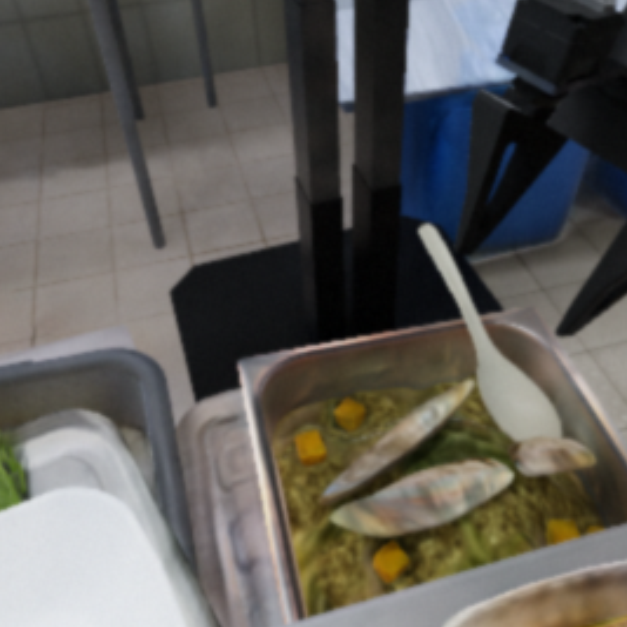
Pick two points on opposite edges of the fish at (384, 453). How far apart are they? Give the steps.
Physical size ≈ 13.7 cm
Edges: (325, 504), (473, 380)
Size in pixels = √((473 − 325)² + (504 − 380)²) = 193 px
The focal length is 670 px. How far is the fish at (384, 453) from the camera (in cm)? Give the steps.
Distance from the camera = focal length × physical size / size in pixels = 670 × 13.7 / 193 = 47.6 cm
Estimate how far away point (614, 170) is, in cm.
180.1
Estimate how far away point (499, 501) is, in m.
0.45
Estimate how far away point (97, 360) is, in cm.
63.1
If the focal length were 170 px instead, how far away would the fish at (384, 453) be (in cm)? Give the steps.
Distance from the camera = focal length × physical size / size in pixels = 170 × 13.7 / 193 = 12.1 cm
